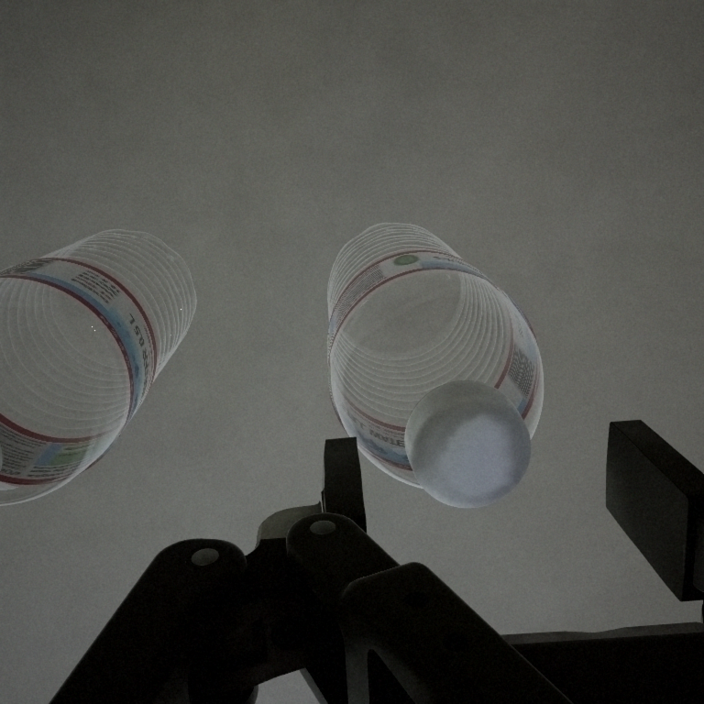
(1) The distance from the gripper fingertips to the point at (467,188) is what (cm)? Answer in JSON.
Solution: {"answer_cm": 20.2}
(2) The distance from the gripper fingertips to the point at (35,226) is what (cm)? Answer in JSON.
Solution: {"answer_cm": 25.5}
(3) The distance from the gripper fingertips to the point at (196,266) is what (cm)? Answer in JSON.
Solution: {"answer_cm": 21.5}
